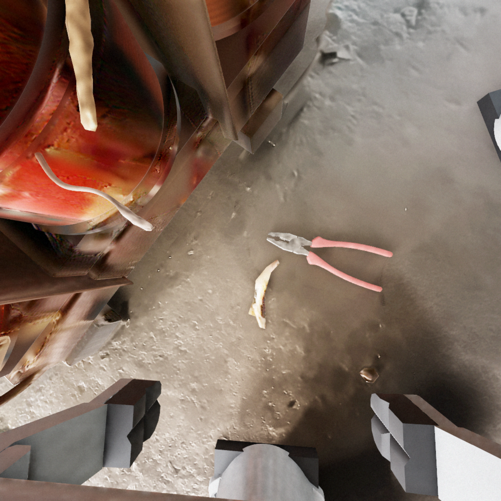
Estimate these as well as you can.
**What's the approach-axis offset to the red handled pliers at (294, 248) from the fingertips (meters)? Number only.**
0.281

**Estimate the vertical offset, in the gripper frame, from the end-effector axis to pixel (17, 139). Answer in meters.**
0.126 up

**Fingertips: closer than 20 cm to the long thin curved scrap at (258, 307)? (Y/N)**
N

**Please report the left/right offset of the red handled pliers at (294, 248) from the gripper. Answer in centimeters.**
5.6 right

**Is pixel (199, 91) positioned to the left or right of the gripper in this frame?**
left

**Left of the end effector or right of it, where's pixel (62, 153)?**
left

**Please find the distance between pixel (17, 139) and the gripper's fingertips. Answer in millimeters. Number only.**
191

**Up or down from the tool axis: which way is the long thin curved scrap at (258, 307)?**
down

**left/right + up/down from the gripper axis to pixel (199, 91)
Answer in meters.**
0.070 left / 0.251 up

